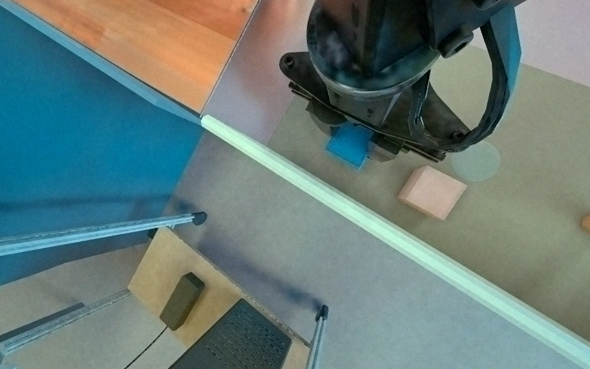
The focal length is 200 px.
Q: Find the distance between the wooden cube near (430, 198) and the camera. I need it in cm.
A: approximately 14.0 centimetres
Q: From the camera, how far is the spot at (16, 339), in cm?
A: approximately 41.7 centimetres
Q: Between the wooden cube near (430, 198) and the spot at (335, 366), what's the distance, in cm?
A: approximately 72.1 centimetres
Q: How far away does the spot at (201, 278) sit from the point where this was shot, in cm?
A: approximately 54.6 centimetres
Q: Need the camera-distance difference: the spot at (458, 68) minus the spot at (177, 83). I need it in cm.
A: approximately 3.7 centimetres
